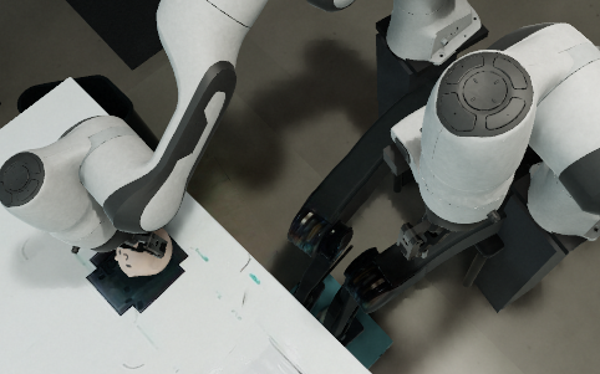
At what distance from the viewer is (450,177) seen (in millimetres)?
445

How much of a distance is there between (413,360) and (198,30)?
1260 mm

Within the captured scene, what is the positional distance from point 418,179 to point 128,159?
1.288 feet

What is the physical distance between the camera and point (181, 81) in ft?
2.31

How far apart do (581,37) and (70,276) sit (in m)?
0.96

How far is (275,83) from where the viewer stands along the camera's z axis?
2.08m

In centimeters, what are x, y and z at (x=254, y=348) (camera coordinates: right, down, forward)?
(-7.3, 27.5, 98.1)

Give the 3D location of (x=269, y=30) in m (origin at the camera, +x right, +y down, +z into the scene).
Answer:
(-0.112, -0.614, 2.180)

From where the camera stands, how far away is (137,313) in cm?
103.7

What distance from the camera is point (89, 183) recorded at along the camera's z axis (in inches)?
29.81

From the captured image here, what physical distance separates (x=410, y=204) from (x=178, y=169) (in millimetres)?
1204

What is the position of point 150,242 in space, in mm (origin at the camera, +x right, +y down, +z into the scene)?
(-233, 87, 922)

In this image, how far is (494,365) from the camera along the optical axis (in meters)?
1.59

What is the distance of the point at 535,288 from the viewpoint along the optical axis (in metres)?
1.65

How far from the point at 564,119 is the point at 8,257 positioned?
3.411 ft

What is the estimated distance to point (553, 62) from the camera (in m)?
0.41

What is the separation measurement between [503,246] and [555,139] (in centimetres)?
91.9

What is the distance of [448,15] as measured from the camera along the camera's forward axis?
3.808 feet
